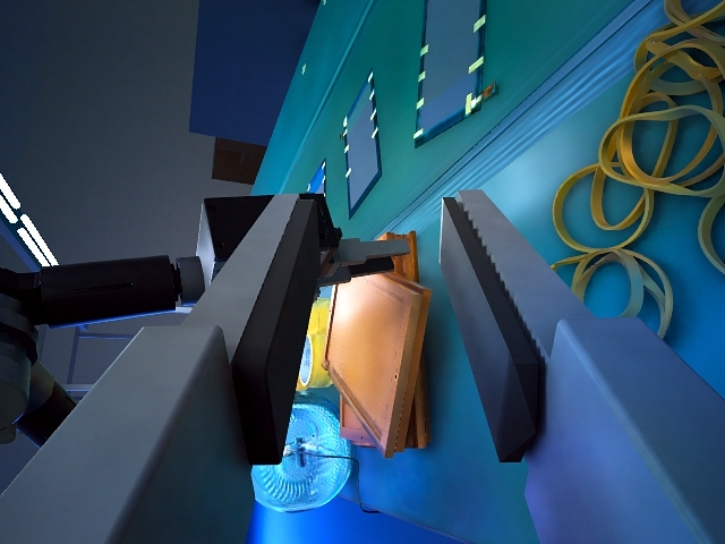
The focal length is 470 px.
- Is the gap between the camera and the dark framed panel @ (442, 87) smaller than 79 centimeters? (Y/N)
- Y.
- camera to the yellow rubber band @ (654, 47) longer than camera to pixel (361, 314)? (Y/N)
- N.
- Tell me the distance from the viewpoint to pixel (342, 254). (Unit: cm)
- 38.4 centimeters.
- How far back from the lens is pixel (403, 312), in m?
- Around 0.463 meters.
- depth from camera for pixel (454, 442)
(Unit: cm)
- It's roughly 46.9 centimeters from the lens.
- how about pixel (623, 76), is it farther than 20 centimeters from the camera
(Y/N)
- Y.
